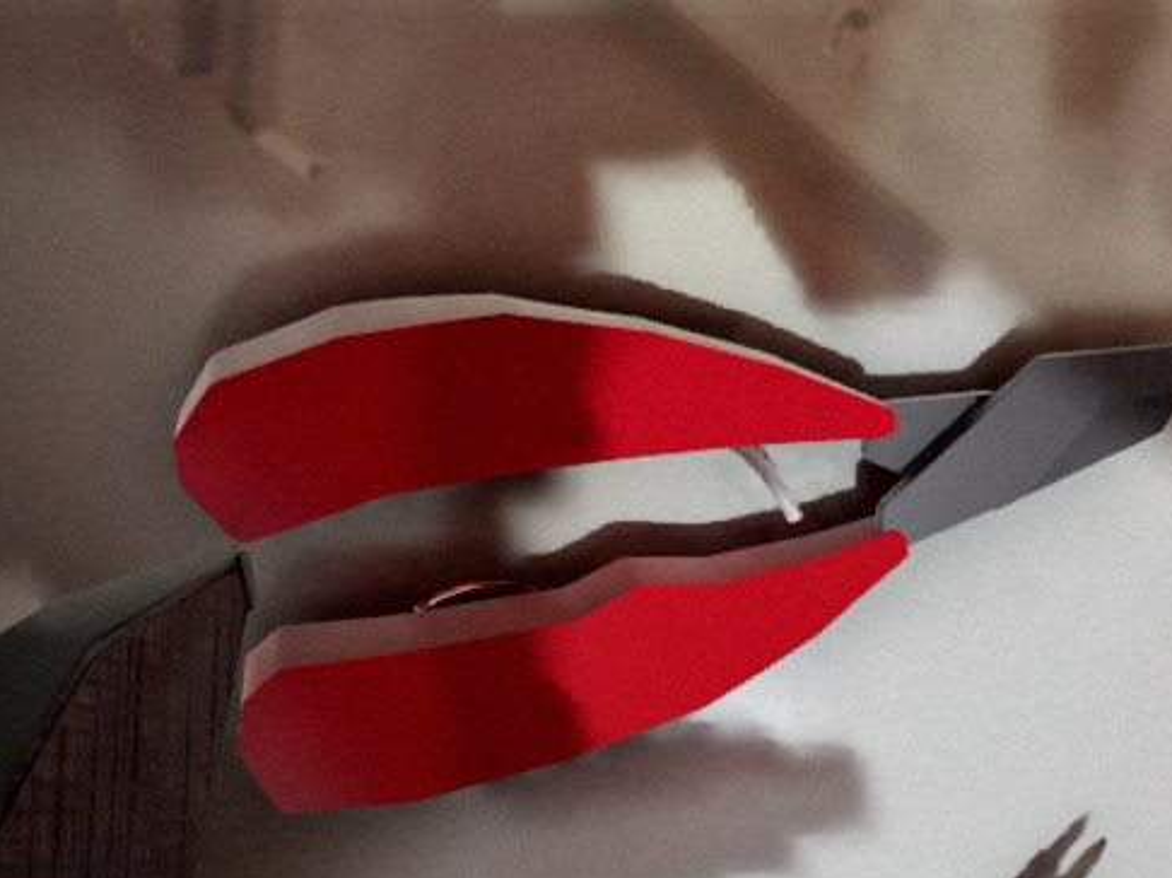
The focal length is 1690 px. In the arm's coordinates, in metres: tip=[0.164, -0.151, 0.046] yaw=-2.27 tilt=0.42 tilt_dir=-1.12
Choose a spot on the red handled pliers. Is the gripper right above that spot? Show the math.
Red handled pliers: pixel (305, 736)
Where the gripper would land: (654, 459)
Gap right in the picture: about -0.042 m
Gap up in the picture: about -0.028 m
Picture right, in the arm's axes = (cos(yaw), sin(yaw)) = (cos(-2.27), sin(-2.27)) = (-0.644, -0.765)
Picture up, in the arm's axes = (-sin(yaw), cos(yaw)) = (0.765, -0.644)
Move = gap right * picture right + gap up * picture up = -0.042 * (-0.644, -0.765) + (-0.028) * (0.765, -0.644) = (0.006, 0.050) m
Target = tip + move = (0.164, -0.151) + (0.006, 0.050) = (0.170, -0.101) m
Length of the move = sqrt(0.006^2 + 0.050^2) = 0.050 m
Lined up (within 0.02 m)? 0.050 >= 0.02, so no
